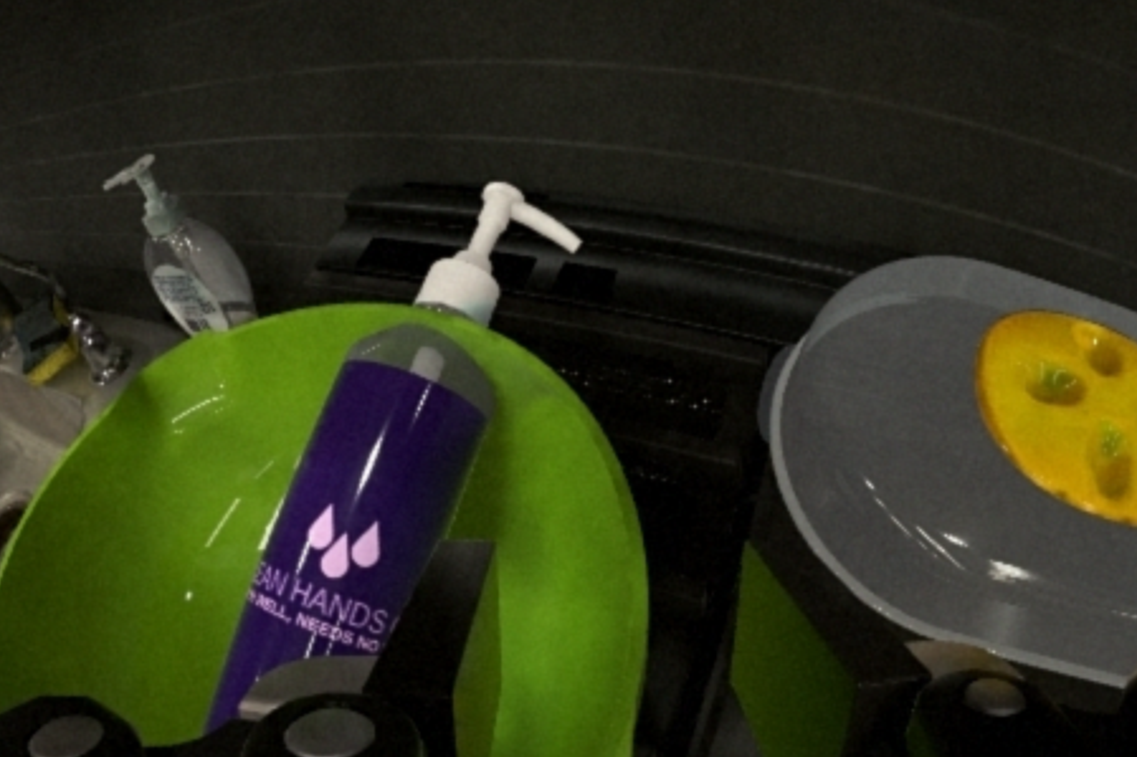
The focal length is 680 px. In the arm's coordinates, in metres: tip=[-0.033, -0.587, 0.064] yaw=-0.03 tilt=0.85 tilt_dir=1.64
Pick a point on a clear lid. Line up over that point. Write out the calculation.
Clear lid: pixel (1118, 459)
Spot straight below the gripper: (626, 697)
Error right in the image ~ 0.174 m
Error up in the image ~ 0.069 m
Image right, in the arm's axes = (cos(yaw), sin(yaw)) = (cos(-0.03), sin(-0.03)) = (1.000, -0.030)
Image up, in the arm's axes = (-sin(yaw), cos(yaw)) = (0.030, 1.000)
Move = error right * image right + error up * image up = 0.174 * (1.000, -0.030) + 0.069 * (0.030, 1.000) = (0.176, 0.064) m
Target = tip + move = (-0.033, -0.587) + (0.176, 0.064) = (0.143, -0.523) m
Length of the move = sqrt(0.176**2 + 0.064**2) = 0.187 m
Already lined up (within 0.02 m)? 0.187 >= 0.02, so no
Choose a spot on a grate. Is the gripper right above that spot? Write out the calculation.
Grate: pixel (730, 373)
Spot straight below the gripper: (626, 697)
Error right in the image ~ 0.052 m
Error up in the image ~ 0.165 m
Image right, in the arm's axes = (cos(yaw), sin(yaw)) = (cos(-0.03), sin(-0.03)) = (1.000, -0.030)
Image up, in the arm's axes = (-sin(yaw), cos(yaw)) = (0.030, 1.000)
Move = error right * image right + error up * image up = 0.052 * (1.000, -0.030) + 0.165 * (0.030, 1.000) = (0.057, 0.163) m
Target = tip + move = (-0.033, -0.587) + (0.057, 0.163) = (0.024, -0.424) m
Length of the move = sqrt(0.057**2 + 0.163**2) = 0.173 m
Lined up (within 0.02 m)? 0.173 >= 0.02, so no
